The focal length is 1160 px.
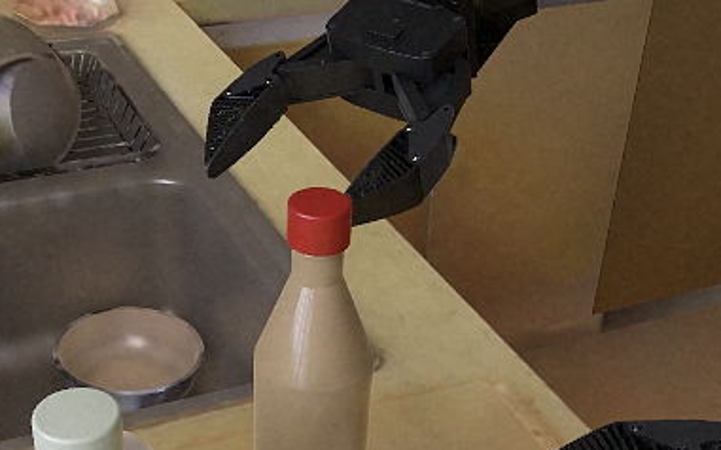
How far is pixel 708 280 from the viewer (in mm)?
2317

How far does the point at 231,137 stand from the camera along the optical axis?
67.9 cm

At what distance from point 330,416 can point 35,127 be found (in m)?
0.642

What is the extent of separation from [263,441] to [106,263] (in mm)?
550

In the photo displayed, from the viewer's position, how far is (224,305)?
1063mm

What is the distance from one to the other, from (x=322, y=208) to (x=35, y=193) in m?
0.583

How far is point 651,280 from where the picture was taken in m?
2.243

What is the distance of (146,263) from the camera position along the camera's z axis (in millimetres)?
1140

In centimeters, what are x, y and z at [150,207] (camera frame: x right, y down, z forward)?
(-20.4, -1.7, 111.6)

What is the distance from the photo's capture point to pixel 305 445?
60.0cm

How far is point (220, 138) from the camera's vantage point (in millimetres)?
677

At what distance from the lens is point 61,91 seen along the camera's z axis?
1.154 metres

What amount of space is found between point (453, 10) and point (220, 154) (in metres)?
0.173

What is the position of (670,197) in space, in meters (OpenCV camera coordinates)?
(0.569, -0.049, 2.153)

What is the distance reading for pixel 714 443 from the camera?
0.466 meters

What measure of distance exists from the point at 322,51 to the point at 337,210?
20.1 centimetres

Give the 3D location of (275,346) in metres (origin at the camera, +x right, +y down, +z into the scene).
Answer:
(-0.044, 0.062, 0.587)
